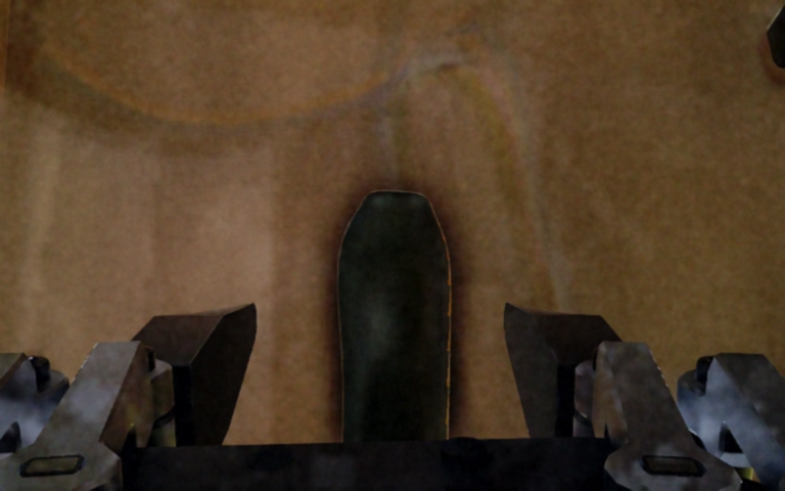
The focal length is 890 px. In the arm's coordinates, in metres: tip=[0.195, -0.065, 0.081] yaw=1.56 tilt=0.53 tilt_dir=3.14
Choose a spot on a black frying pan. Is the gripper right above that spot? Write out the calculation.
Black frying pan: at (384, 377)
Spot straight below the gripper: (383, 359)
Error right in the picture: about 0.000 m
Error up in the picture: about -0.005 m
Picture right, in the arm's axes = (cos(yaw), sin(yaw)) = (cos(1.56), sin(1.56)) = (0.011, 1.000)
Picture up, in the arm's axes = (-sin(yaw), cos(yaw)) = (-1.000, 0.011)
Move = error right * picture right + error up * picture up = 0.000 * (0.011, 1.000) + (-0.005) * (-1.000, 0.011) = (0.005, 0.000) m
Target = tip + move = (0.195, -0.065) + (0.005, 0.000) = (0.200, -0.065) m
Length of the move = sqrt(0.005^2 + 0.000^2) = 0.005 m
Lined up (within 0.02 m)? 0.005 < 0.02, so yes
